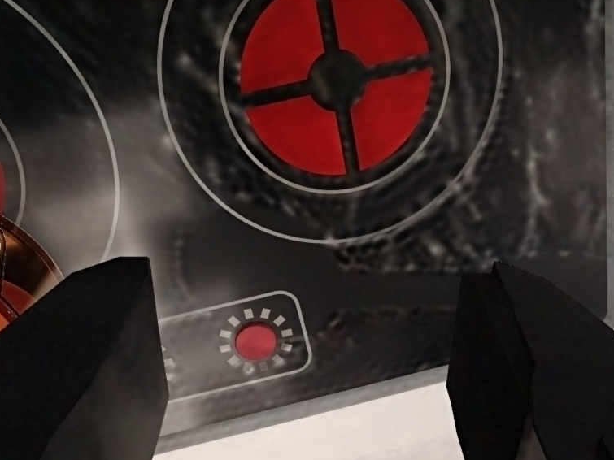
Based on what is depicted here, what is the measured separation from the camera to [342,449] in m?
0.195

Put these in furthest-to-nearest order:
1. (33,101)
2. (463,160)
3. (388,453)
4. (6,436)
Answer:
1. (388,453)
2. (463,160)
3. (33,101)
4. (6,436)

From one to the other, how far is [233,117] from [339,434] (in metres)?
0.114

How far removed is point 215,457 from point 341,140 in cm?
11.5

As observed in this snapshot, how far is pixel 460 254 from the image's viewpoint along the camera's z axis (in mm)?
170

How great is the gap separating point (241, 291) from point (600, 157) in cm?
11.2

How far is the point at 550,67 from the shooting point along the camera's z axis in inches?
6.05

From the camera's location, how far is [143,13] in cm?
13.6

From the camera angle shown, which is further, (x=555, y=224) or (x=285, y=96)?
(x=555, y=224)

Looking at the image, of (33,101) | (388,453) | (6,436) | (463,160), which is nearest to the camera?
(6,436)

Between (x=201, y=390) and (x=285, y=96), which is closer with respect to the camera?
(x=285, y=96)

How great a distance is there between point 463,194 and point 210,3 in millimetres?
86

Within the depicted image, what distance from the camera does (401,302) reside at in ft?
0.568

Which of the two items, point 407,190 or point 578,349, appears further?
point 407,190

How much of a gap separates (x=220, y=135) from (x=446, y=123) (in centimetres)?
6.1

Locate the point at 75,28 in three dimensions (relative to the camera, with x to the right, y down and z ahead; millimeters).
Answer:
(-55, -48, 135)

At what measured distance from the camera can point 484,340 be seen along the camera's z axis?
0.230ft

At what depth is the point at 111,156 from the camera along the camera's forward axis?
146 millimetres

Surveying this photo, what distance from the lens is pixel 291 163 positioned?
0.503ft

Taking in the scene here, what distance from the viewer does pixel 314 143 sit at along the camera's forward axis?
15.2 centimetres

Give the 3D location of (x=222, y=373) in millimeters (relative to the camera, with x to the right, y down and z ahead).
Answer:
(-26, 44, 174)

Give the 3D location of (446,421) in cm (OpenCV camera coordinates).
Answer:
(4.9, 6.7, 19.7)
